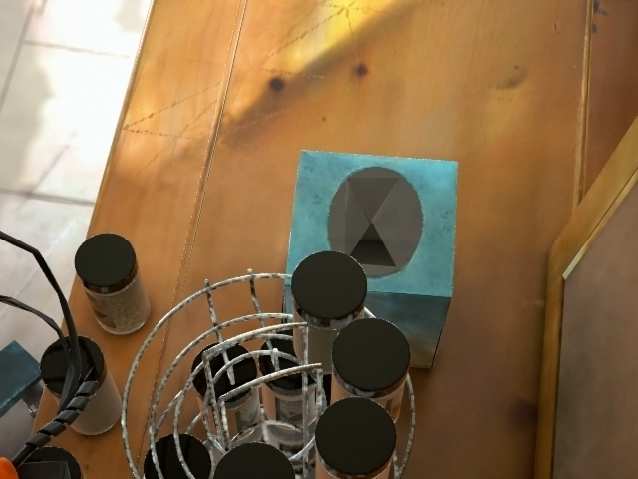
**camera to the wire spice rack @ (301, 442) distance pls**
~33.9 in

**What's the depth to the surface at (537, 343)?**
~35.7 in

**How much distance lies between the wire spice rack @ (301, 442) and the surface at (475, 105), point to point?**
~13.3 in

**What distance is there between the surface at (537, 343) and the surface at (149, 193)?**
~13.3 in

